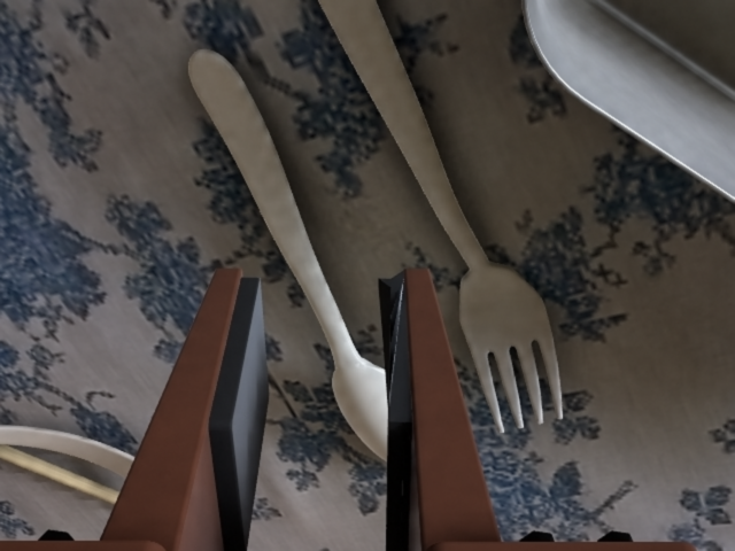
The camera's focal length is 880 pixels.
Operator: How far away does the white fork near column 358, row 28 sit from the point where this was shot? Reply in plain English.
Robot: In camera coordinates, the white fork near column 358, row 28 has a depth of 214 millimeters.
Operator: Using depth, how far is point column 399, row 512 from the white fork near column 358, row 28? Reply in plain English.
Robot: The distance from point column 399, row 512 to the white fork near column 358, row 28 is 132 millimeters.
Operator: How long would a straight line from point column 672, row 36 to point column 571, row 549 be? Reply in plain English.
Robot: The distance from point column 672, row 36 to point column 571, row 549 is 157 millimeters.
Operator: Distance of point column 582, row 497 relative to the light chopstick near column 90, row 484? Reply in plain English.
Robot: From the light chopstick near column 90, row 484 to point column 582, row 497 it is 186 millimeters.
Operator: Tell me how far into the scene point column 79, row 257 sits, measured from the camera. Reply in plain English.
Robot: The depth of point column 79, row 257 is 280 millimeters.
Operator: Between point column 571, row 549 and the light chopstick near column 90, row 484, which is nearer the lens? Reply in plain English.
Robot: Of the two, the light chopstick near column 90, row 484 and point column 571, row 549, the one nearest the camera is point column 571, row 549.
